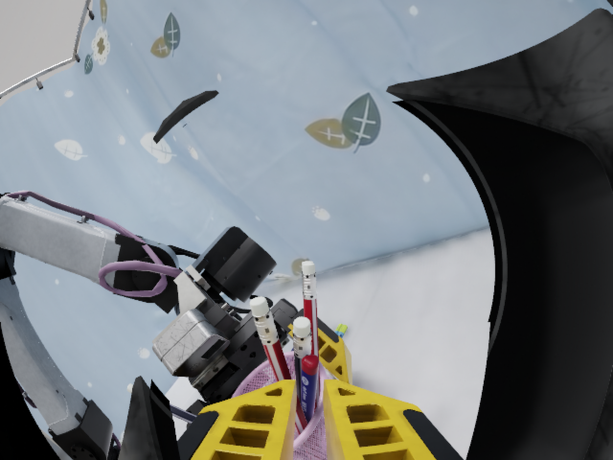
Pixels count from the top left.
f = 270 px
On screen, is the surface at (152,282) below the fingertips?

No.

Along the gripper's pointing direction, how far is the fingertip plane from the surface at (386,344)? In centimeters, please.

14.0 centimeters more.

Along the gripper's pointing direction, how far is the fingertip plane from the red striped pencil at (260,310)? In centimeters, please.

1.2 centimeters more.

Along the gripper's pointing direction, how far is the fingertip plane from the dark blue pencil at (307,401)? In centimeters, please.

1.2 centimeters more.

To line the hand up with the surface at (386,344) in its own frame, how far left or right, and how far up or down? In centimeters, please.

The gripper should go 8.1 centimeters right and 10.2 centimeters down.

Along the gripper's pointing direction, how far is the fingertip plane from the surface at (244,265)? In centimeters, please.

18.3 centimeters more.

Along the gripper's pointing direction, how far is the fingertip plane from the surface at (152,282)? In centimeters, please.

13.1 centimeters more.

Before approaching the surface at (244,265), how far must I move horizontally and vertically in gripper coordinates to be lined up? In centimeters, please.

Go 6.6 centimeters left and 3.0 centimeters down.

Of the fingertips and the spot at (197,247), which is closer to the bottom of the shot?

The fingertips are nearer the bottom of the shot than the spot at (197,247).

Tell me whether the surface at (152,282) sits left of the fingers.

Yes.

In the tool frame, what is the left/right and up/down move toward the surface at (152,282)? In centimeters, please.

To center the surface at (152,282) on the tool axis, the gripper moves 14.6 centimeters left and 2.7 centimeters down.

